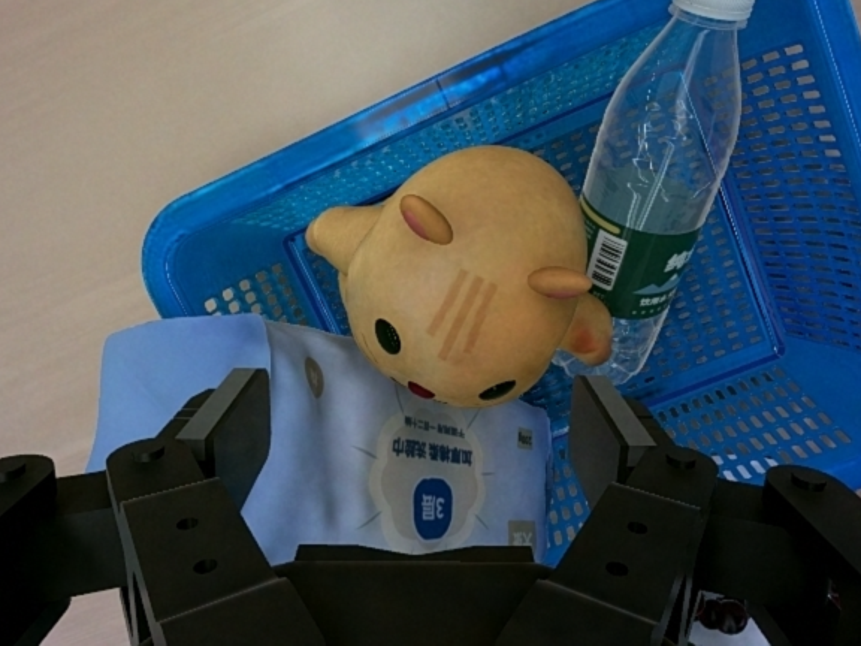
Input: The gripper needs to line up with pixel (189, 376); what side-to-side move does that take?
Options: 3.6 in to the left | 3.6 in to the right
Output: 3.6 in to the left
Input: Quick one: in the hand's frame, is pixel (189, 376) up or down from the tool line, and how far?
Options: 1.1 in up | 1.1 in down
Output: 1.1 in down
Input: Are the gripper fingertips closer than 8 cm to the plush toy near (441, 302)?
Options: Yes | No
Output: Yes
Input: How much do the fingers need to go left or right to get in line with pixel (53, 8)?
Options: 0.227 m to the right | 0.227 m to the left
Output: 0.227 m to the left
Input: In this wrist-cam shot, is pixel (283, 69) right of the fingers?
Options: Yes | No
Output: No
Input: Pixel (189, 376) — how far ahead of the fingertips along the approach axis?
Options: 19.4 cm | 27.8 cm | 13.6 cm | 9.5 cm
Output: 9.5 cm
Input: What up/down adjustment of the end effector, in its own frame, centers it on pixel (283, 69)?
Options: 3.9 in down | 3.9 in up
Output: 3.9 in up
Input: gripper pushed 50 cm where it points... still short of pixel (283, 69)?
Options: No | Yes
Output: No
